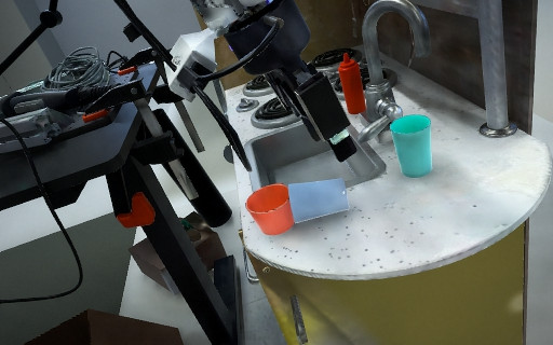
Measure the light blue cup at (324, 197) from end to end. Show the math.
Actual span: about 6.6 cm
Edge pixels: (290, 204), (346, 193)
Span in the image = sqrt((346 - 290)^2 + (204 - 193)^2) = 57 px
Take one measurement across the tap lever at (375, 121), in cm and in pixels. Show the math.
Actual span: about 6.7 cm
Edge pixels: (358, 135), (397, 105)
Span in the image = sqrt((397 - 358)^2 + (135 - 105)^2) = 49 px
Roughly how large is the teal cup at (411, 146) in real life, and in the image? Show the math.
Actual span: about 7.8 cm
Edge pixels: (410, 115), (412, 177)
Span in the image = sqrt((412 - 410)^2 + (177 - 115)^2) = 62 px
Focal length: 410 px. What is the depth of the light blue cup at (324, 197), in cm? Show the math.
Depth = focal length * actual span / span in the image = 410 * 6.6 / 57 = 47.5 cm
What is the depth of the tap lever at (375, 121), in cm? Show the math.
Depth = focal length * actual span / span in the image = 410 * 6.7 / 49 = 56.1 cm
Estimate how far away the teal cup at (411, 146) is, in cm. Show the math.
Depth = focal length * actual span / span in the image = 410 * 7.8 / 62 = 51.6 cm
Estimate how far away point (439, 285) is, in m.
0.630
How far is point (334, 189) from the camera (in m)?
0.473
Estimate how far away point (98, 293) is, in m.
1.413
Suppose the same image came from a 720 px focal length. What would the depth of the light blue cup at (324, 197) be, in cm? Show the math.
Depth = focal length * actual span / span in the image = 720 * 6.6 / 57 = 83.4 cm
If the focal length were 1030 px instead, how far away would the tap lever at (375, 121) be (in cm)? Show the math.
Depth = focal length * actual span / span in the image = 1030 * 6.7 / 49 = 140.8 cm
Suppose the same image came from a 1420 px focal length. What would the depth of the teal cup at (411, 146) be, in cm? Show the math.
Depth = focal length * actual span / span in the image = 1420 * 7.8 / 62 = 178.6 cm
